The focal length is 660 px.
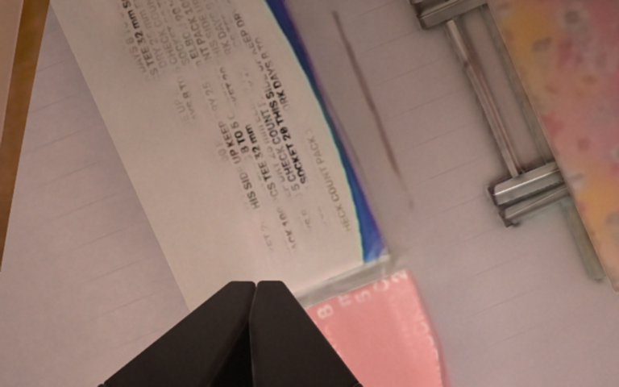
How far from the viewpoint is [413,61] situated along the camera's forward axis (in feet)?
3.561

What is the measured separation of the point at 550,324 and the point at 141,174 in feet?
2.333

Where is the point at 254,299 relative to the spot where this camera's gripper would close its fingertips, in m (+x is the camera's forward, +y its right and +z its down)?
(-0.011, 0.000, -0.002)

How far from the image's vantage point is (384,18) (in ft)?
3.561

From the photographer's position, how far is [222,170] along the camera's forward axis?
108.0cm

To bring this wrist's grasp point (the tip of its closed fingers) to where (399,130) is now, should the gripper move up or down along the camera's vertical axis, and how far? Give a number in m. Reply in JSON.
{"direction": "up", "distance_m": 0.120}

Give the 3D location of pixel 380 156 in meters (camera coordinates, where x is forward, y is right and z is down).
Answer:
(1.084, 0.115, -0.060)

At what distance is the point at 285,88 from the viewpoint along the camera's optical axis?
1081mm

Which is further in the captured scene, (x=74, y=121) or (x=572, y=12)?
(x=74, y=121)

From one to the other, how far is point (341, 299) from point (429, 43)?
0.441 meters

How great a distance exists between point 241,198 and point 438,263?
1.108 feet

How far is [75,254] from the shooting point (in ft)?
3.548

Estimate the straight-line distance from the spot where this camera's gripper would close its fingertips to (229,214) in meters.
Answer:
0.983

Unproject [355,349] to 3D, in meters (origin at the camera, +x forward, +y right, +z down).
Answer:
(1.080, 0.075, 0.254)

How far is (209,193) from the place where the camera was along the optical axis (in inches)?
42.51

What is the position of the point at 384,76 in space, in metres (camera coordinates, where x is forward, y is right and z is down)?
(1.085, 0.122, -0.192)

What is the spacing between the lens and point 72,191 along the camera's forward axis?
108.2 centimetres

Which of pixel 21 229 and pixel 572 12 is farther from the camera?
pixel 21 229

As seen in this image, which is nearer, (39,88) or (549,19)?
(549,19)

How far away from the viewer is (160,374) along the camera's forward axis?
0.231 ft

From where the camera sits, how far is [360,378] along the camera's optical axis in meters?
1.080

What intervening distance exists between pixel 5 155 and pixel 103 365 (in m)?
1.065

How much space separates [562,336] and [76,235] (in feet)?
2.657

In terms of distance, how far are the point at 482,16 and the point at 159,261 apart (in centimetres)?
66.2

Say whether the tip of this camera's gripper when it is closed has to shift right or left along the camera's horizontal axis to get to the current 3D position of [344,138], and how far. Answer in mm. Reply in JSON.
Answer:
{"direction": "right", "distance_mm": 65}
